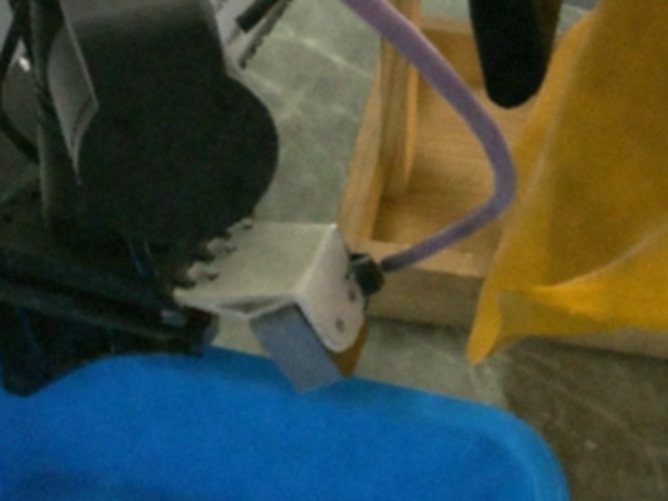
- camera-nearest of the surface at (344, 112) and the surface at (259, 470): The surface at (259, 470).
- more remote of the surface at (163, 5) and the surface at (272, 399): The surface at (272, 399).
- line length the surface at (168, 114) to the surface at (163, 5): 3 cm.
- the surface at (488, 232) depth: 60 cm.
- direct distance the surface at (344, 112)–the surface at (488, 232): 16 cm.
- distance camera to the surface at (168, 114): 25 cm.
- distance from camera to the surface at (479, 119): 22 cm.
